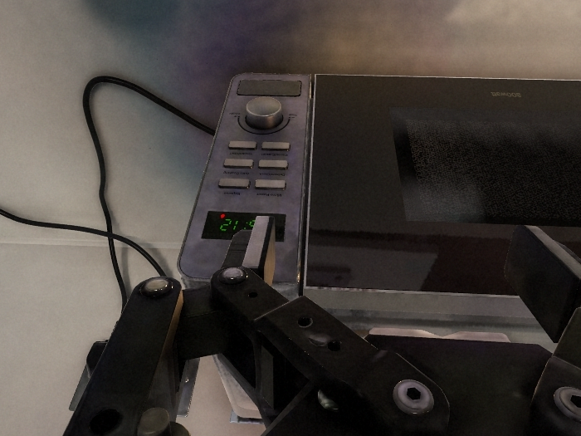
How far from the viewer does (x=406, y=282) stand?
25.6cm

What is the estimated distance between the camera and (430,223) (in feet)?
0.94

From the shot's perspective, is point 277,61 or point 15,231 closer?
point 277,61

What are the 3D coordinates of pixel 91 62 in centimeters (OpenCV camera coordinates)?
(-20.6, -16.1, 43.5)

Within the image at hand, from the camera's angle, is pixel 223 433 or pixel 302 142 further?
pixel 223 433

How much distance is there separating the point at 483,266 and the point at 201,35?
32.5cm

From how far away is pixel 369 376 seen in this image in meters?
0.07

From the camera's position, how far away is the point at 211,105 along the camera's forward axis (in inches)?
18.31

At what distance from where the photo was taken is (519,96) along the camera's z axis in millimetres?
379

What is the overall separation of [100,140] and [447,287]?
1.449 feet

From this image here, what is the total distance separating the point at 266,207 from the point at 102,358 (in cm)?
21.7

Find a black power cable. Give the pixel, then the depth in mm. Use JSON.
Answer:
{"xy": [149, 95], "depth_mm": 454}

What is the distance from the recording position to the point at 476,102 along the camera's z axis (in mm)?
374

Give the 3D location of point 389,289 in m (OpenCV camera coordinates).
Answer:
(0.060, 0.043, 0.253)

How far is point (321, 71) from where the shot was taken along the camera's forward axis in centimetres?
42.4

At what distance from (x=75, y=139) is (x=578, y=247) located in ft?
1.73

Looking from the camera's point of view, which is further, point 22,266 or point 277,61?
point 22,266

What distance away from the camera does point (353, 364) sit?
3.00 inches
